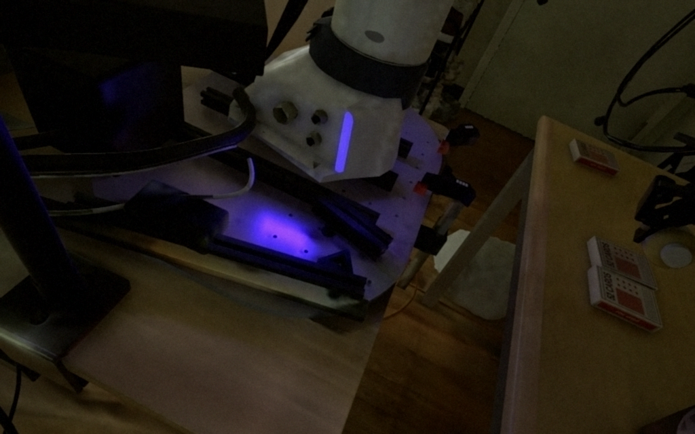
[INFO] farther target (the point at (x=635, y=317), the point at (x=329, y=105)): point at (x=635, y=317)
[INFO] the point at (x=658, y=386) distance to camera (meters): 0.48
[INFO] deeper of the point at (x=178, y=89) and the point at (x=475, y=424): point at (x=475, y=424)
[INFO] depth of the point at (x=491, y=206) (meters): 1.10
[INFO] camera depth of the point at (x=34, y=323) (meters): 0.31
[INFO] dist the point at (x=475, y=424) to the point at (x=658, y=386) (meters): 0.82
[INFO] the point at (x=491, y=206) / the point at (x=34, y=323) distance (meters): 1.04
